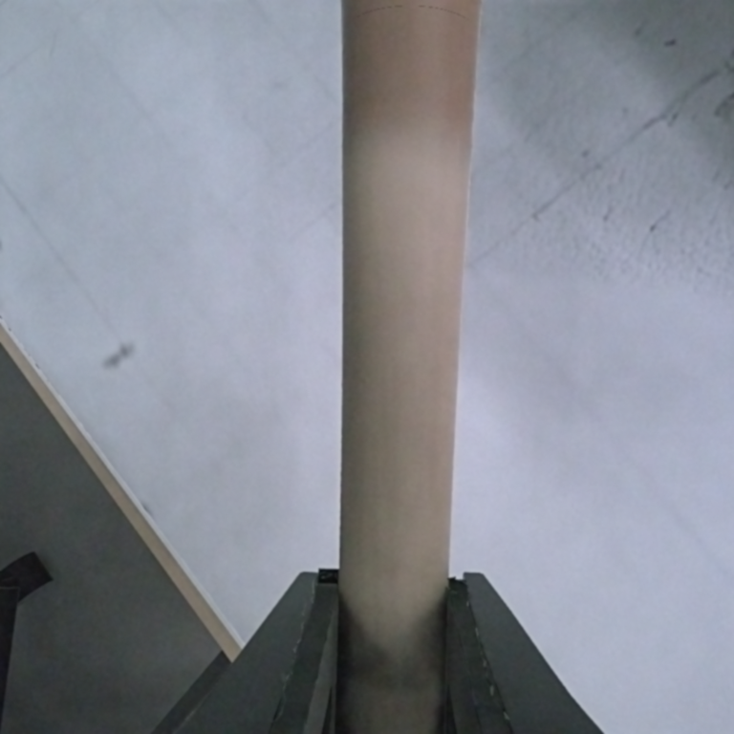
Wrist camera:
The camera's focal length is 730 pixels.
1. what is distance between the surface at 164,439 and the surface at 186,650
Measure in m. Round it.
0.77 meters
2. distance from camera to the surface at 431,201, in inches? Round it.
3 inches
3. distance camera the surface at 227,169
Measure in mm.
221 millimeters
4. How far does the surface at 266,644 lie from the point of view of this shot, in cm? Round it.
7 centimeters
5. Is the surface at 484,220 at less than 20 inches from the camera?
yep
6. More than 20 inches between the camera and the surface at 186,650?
yep
